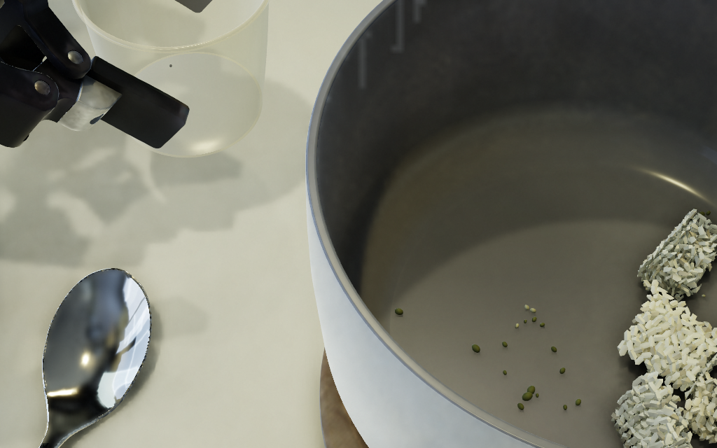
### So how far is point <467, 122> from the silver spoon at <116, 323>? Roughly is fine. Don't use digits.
Six inches

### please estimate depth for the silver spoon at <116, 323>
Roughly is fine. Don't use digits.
Seventeen inches

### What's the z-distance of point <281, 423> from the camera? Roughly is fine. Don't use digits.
Sixteen inches

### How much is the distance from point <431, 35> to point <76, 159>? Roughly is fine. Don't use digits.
Seven inches

